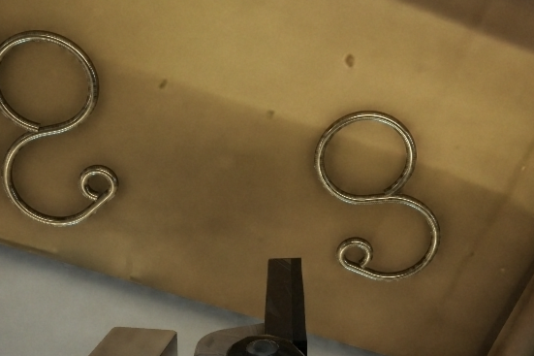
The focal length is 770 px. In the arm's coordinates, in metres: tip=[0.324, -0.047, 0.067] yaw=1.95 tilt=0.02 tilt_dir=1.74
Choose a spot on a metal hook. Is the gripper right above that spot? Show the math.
Metal hook: pixel (434, 241)
Going straight down, the gripper lands at: (364, 157)
Gap right in the picture ≈ 0.028 m
Gap up in the picture ≈ -0.033 m
Picture right, in the arm's axes = (cos(yaw), sin(yaw)) = (cos(1.95), sin(1.95)) = (-0.370, 0.929)
Picture up, in the arm's axes = (-sin(yaw), cos(yaw)) = (-0.929, -0.370)
Move = gap right · picture right + gap up · picture up = 0.028 · (-0.370, 0.929) + (-0.033) · (-0.929, -0.370) = (0.020, 0.038) m
New position = tip + move = (0.324, -0.047) + (0.020, 0.038) = (0.344, -0.009) m
Length of the move = √(0.020² + 0.038²) = 0.043 m
Lined up (within 0.02 m)? 0.043 ≥ 0.02, so no
